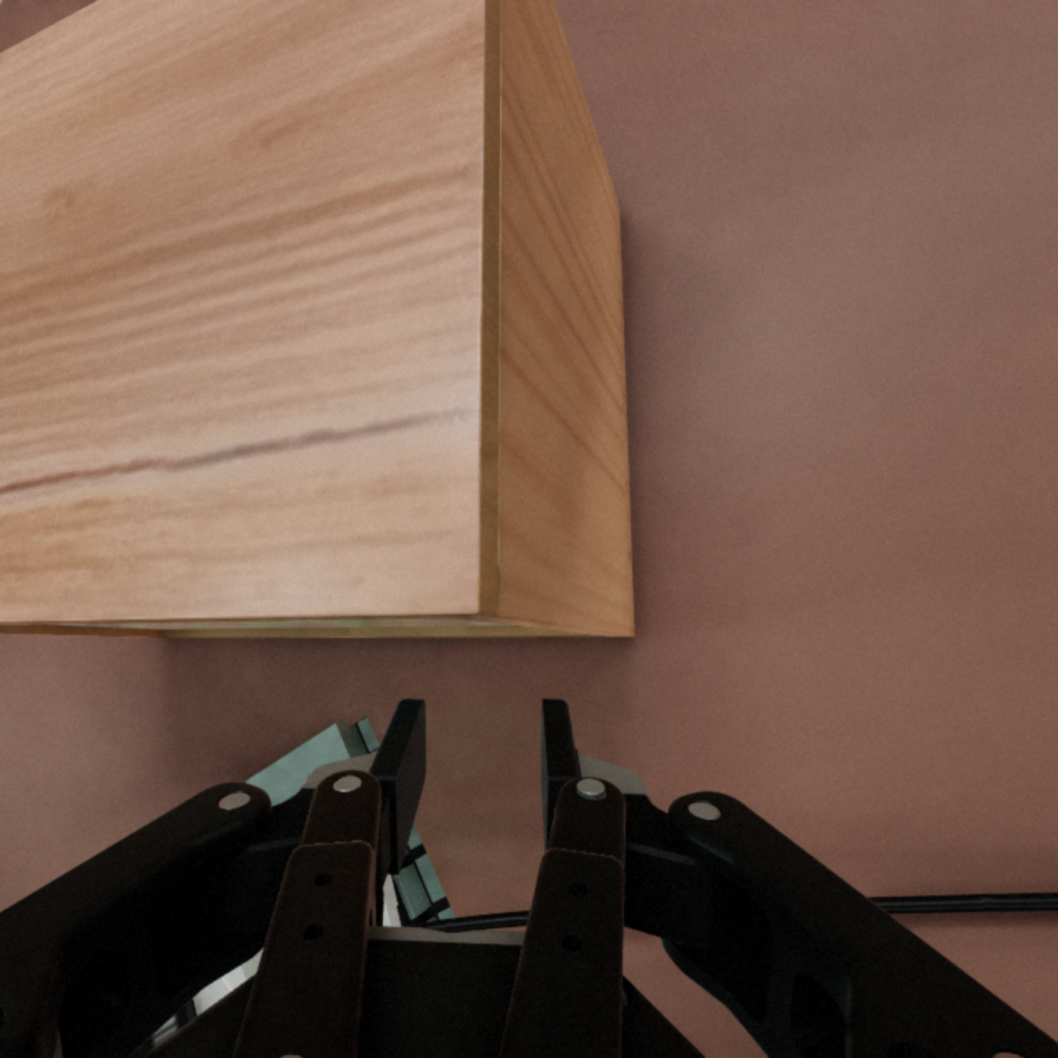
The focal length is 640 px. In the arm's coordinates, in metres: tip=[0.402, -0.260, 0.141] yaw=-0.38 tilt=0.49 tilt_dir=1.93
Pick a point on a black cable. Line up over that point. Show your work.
Black cable: pixel (966, 904)
Spot straight below the gripper: (627, 693)
Gap right in the image ≈ 0.136 m
Gap up in the image ≈ -0.075 m
Image right, in the arm's axes = (cos(yaw), sin(yaw)) = (cos(-0.38), sin(-0.38)) = (0.929, -0.371)
Image up, in the arm's axes = (-sin(yaw), cos(yaw)) = (0.371, 0.929)
Move = gap right × image right + gap up × image up = 0.136 × (0.929, -0.371) + (-0.075) × (0.371, 0.929) = (0.099, -0.120) m
Target = tip + move = (0.402, -0.260) + (0.099, -0.120) = (0.501, -0.380) m
Length of the move = √(0.099² + (-0.120)²) = 0.156 m
Lined up before the move (within 0.02 m)? 0.156 ≥ 0.02, so no
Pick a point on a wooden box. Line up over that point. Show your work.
Wooden box: pixel (138, 205)
Spot straight below the gripper: (627, 693)
Gap right in the image ≈ -0.132 m
Gap up in the image ≈ 0.177 m
Image right, in the arm's axes = (cos(yaw), sin(yaw)) = (cos(-0.38), sin(-0.38)) = (0.929, -0.371)
Image up, in the arm's axes = (-sin(yaw), cos(yaw)) = (0.371, 0.929)
Move = gap right × image right + gap up × image up = -0.132 × (0.929, -0.371) + 0.177 × (0.371, 0.929) = (-0.057, 0.213) m
Target = tip + move = (0.402, -0.260) + (-0.057, 0.213) = (0.345, -0.047) m
Length of the move = √((-0.057)² + 0.213²) = 0.220 m
Lined up before the move (within 0.02 m)? 0.220 ≥ 0.02, so no
